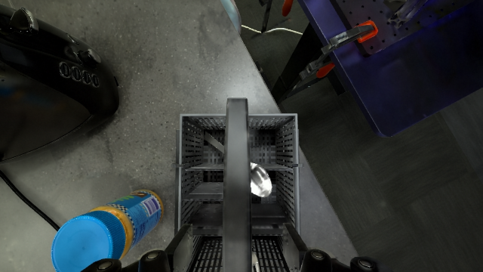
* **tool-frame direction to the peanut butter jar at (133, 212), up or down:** Down
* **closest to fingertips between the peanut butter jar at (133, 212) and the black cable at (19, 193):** The peanut butter jar
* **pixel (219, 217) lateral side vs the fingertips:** Left
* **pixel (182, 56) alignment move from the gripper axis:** Left: 11 centimeters, up: 24 centimeters
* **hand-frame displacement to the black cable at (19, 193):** Left: 40 centimeters, down: 2 centimeters, forward: 19 centimeters
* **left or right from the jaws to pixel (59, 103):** Left
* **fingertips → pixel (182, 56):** 33 centimeters
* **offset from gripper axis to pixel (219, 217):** Left: 3 centimeters, down: 4 centimeters
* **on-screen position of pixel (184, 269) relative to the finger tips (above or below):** Below
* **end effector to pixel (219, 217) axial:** 14 centimeters
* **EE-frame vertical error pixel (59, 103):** Up: 12 centimeters
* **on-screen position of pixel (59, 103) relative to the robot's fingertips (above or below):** Above
